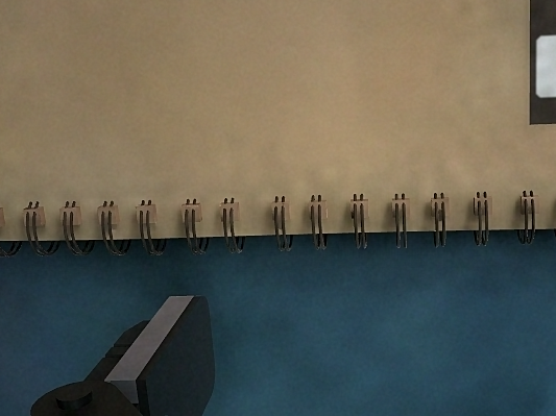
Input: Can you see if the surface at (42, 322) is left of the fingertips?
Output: yes
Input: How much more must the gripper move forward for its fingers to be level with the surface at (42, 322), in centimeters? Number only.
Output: 0.9
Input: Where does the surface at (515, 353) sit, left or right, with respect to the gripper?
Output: right
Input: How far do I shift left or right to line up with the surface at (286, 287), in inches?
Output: left 1.1
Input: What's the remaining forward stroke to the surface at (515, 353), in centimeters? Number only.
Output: 1.0
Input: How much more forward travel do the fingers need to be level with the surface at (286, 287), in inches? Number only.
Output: 0.4
